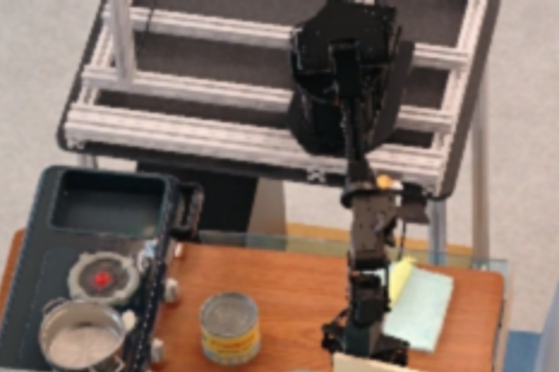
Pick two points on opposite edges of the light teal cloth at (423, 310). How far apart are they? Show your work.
Real span ≈ 6.1 cm
Edges: (395, 300), (443, 318)
Span in pixels = √((443 - 395)² + (318 - 300)²) = 51 px
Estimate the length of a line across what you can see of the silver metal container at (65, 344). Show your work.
Real span ≈ 9.2 cm
Edges: (40, 334), (122, 341)
Span in pixels = √((122 - 40)² + (341 - 334)²) = 82 px
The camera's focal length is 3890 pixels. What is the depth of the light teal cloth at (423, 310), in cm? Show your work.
Distance from the camera = focal length · real span / span in pixels = 3890 · 6.1 / 51 = 465.3 cm
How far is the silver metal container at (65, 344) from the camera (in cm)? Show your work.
Distance from the camera = focal length · real span / span in pixels = 3890 · 9.2 / 82 = 436.4 cm
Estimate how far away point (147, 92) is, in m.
4.76
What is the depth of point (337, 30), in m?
4.31
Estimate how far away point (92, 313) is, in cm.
442.3
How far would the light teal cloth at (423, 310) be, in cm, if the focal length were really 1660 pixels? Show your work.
Distance from the camera = focal length · real span / span in pixels = 1660 · 6.1 / 51 = 198.5 cm
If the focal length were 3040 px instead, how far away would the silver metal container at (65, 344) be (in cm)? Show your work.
Distance from the camera = focal length · real span / span in pixels = 3040 · 9.2 / 82 = 341.1 cm
